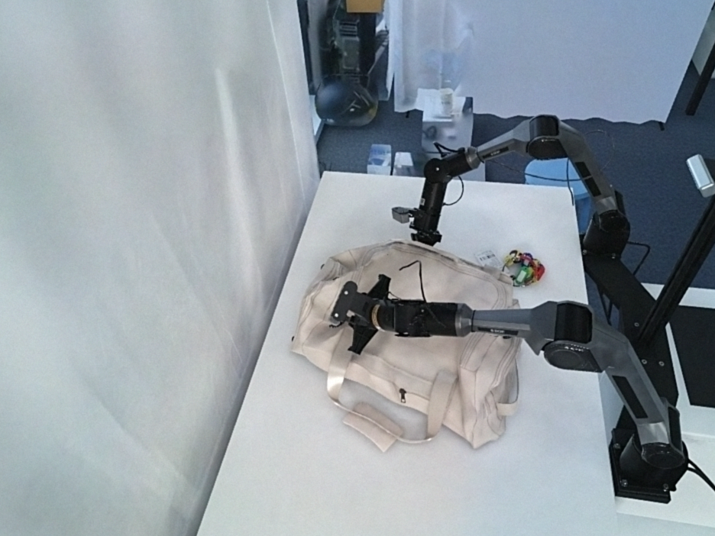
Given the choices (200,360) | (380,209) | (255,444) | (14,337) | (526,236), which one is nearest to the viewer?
(14,337)

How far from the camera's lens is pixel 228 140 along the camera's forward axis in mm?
1081

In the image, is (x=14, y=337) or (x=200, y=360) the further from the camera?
(x=200, y=360)

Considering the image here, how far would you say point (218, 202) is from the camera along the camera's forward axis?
1055mm

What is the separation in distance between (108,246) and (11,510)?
324mm

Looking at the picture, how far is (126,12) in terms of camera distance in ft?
2.36

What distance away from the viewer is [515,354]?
107.5cm

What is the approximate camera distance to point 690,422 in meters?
1.12

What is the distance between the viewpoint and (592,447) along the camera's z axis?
1.08m

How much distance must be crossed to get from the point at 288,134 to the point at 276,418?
0.74 m

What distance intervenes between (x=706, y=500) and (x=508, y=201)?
0.88 m

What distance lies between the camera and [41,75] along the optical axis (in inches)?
23.11

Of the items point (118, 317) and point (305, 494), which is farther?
point (305, 494)

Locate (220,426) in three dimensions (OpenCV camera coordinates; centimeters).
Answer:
(-29.1, 33.7, 117.8)

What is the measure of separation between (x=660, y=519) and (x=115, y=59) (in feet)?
5.36

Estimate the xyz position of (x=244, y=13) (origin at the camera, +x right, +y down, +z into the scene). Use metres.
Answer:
(-0.223, -0.501, 1.076)

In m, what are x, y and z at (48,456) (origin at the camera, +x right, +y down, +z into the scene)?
(-0.368, 0.225, 0.660)

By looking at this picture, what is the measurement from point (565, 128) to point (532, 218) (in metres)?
0.36

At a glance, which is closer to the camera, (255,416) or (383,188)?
(255,416)

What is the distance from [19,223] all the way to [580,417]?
1.04 metres

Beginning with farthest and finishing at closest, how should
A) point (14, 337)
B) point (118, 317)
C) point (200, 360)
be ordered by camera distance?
point (200, 360)
point (118, 317)
point (14, 337)

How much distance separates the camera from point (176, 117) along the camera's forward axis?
867 mm

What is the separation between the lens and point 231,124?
1091 mm
